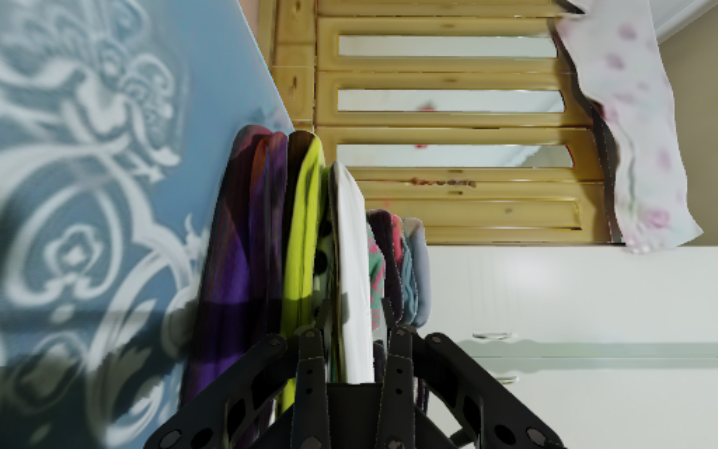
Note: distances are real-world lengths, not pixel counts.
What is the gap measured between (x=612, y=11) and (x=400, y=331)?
1.994 m

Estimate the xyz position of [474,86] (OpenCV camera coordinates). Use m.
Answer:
(0.600, -0.716, 1.076)

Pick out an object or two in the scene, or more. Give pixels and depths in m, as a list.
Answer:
- white folded shirt (349,278): 0.186 m
- lime folded shirt (307,211): 0.175 m
- grey-blue folded sweater (418,312): 0.624 m

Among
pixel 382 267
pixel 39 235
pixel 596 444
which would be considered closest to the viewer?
pixel 39 235

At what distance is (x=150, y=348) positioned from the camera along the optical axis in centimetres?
12.2

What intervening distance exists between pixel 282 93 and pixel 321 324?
124.4cm

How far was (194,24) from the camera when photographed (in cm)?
14.4

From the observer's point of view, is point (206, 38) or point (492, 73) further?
point (492, 73)

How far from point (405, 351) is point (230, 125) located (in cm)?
22.5

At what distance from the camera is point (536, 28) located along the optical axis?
1123 mm

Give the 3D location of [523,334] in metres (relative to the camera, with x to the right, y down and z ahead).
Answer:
(0.703, 0.470, 0.885)

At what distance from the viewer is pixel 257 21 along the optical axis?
112.7cm

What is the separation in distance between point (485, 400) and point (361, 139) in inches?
42.58

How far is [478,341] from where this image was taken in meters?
0.880

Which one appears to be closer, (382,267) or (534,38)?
(382,267)

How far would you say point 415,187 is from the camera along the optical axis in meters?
1.002

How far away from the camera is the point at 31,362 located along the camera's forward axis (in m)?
0.077

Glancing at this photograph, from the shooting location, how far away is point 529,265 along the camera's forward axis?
924 millimetres
